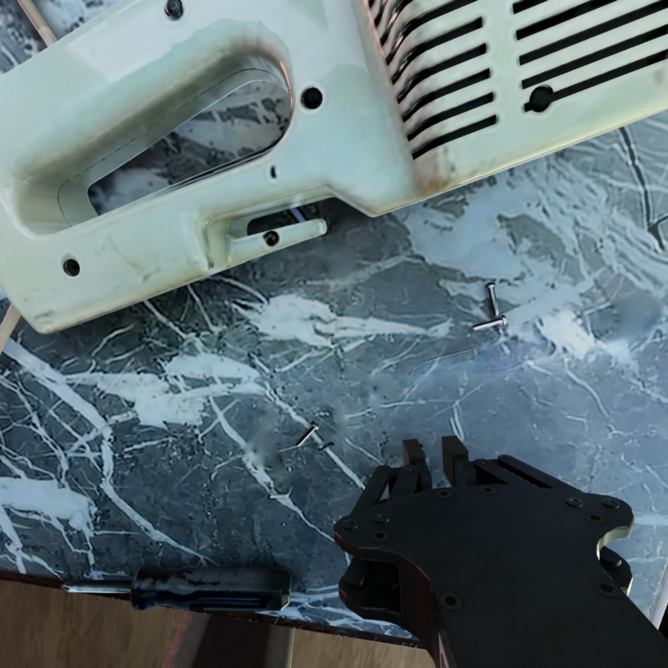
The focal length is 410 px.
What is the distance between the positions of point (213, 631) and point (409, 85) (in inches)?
27.74

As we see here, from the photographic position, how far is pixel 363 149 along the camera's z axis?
4.96 inches

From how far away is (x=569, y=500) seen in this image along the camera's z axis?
0.415 feet

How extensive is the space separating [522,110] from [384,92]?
40mm

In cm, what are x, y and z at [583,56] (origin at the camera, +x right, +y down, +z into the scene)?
(6.3, -7.0, 10.2)

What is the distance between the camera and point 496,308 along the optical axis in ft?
0.66

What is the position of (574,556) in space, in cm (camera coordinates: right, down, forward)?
(6.2, 5.7, 10.4)

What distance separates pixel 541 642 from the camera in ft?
0.27

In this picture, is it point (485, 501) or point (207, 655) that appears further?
point (207, 655)

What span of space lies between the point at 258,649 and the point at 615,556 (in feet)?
1.99

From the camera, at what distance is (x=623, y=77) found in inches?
4.09

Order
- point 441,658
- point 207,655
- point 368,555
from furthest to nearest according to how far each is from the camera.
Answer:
point 207,655
point 368,555
point 441,658

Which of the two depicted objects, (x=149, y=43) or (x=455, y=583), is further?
(x=149, y=43)

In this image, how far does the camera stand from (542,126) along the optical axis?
109mm

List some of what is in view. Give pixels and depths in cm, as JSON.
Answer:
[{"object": "black handled screwdriver", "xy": [190, 588], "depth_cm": 20.6}, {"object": "beige power cord", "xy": [46, 32], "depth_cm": 17.9}]

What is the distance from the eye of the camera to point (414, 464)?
0.564 ft

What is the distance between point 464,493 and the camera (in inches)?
5.38
